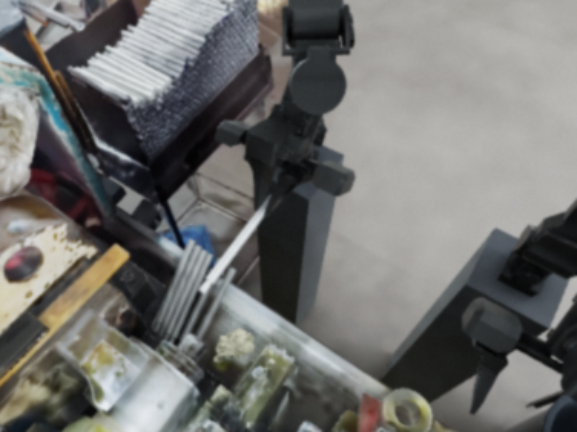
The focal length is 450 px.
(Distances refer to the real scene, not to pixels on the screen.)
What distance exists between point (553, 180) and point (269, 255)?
1.423 metres

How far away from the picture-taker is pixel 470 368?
41.33 inches

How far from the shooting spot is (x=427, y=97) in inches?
89.90

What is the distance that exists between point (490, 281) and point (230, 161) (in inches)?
55.62

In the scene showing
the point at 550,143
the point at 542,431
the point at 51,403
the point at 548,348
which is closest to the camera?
the point at 548,348

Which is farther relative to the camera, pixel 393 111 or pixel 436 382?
pixel 393 111

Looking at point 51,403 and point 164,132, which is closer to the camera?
point 51,403

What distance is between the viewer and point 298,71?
462 mm

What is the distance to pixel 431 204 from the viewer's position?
194.4cm

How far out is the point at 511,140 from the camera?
2.141 meters

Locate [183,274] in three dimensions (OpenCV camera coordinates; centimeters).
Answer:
(-18.3, 10.2, 75.8)

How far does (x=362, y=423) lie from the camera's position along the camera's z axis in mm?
645

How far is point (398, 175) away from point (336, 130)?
1.186 ft

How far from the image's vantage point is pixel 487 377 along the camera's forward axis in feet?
1.430

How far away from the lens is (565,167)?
81.16 inches

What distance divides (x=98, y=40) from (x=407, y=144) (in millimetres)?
1421

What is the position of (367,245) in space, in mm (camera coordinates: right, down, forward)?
(308, 119, 1830)
